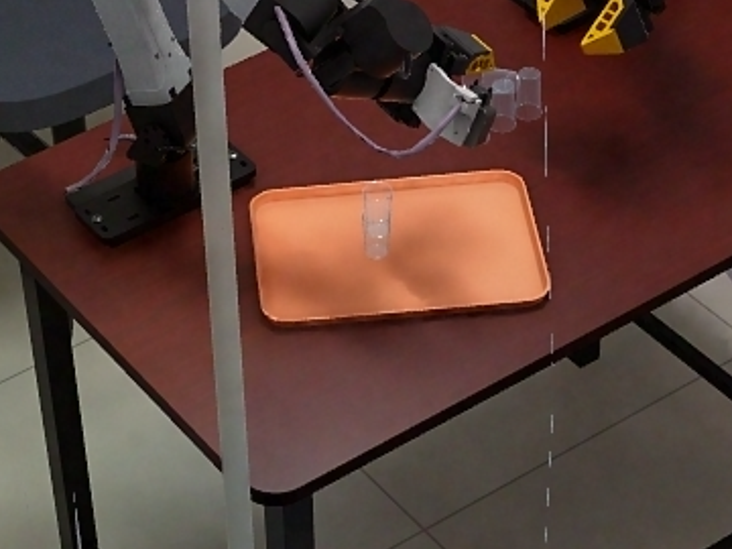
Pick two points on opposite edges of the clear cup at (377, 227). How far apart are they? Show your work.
Physical size: about 5.9 cm
Opposite edges: (377, 203), (377, 260)
Size in the image = 260 - 203 = 57 px
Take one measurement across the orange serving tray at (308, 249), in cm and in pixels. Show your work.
Physical size: about 29.7 cm
Opposite edges: (256, 260), (538, 236)
Size in the image = sqrt((538 - 256)^2 + (260 - 236)^2) = 283 px
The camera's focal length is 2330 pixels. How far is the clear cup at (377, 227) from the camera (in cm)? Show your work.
Depth = focal length * physical size / size in the image = 2330 * 5.9 / 57 = 241.2 cm
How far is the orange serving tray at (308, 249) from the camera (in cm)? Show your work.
Depth = focal length * physical size / size in the image = 2330 * 29.7 / 283 = 244.5 cm
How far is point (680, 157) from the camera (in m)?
2.525
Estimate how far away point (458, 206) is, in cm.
249.2
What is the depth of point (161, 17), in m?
2.390
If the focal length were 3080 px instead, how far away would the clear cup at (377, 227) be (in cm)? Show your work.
Depth = focal length * physical size / size in the image = 3080 * 5.9 / 57 = 318.8 cm
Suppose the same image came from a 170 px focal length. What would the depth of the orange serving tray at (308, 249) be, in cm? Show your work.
Depth = focal length * physical size / size in the image = 170 * 29.7 / 283 = 17.8 cm
